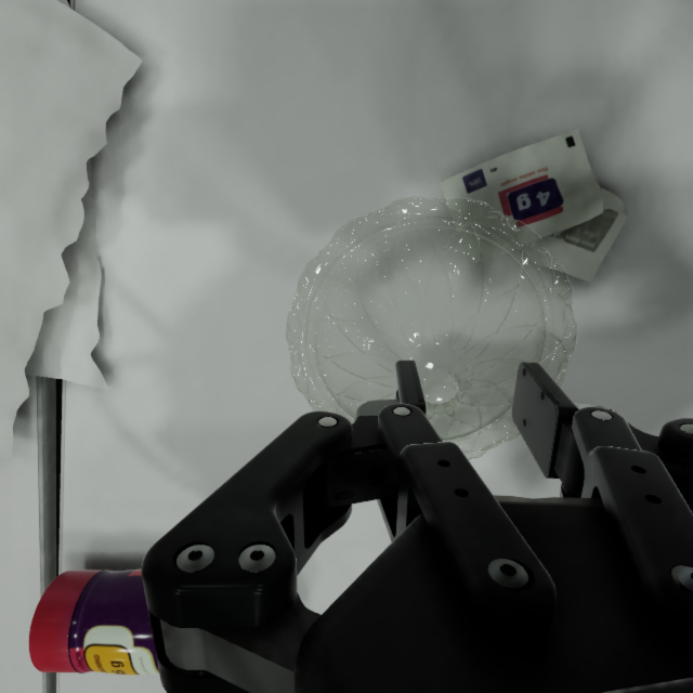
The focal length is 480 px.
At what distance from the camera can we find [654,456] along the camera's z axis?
0.09m

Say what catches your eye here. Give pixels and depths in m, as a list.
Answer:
- white sugar packet [545,179]: 0.189 m

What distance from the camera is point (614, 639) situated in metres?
0.07

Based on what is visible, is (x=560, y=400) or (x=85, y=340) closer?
(x=560, y=400)

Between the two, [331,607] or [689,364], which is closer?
[331,607]

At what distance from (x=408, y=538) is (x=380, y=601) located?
14mm

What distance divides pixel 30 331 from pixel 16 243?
0.04 metres

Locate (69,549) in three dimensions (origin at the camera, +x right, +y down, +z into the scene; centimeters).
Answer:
(-16.2, 11.9, 28.2)

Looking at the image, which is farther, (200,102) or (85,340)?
(85,340)

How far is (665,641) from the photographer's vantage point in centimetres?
6.4

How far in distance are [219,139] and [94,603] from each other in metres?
0.24

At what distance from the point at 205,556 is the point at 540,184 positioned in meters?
0.18

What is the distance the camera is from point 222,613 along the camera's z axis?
72mm

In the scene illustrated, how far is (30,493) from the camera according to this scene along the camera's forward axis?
0.27 metres

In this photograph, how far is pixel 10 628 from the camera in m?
0.31

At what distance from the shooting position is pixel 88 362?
0.23 m

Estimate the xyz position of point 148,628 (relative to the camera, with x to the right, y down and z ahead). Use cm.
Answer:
(-9.8, 14.0, 23.9)

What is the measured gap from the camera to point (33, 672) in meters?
0.32
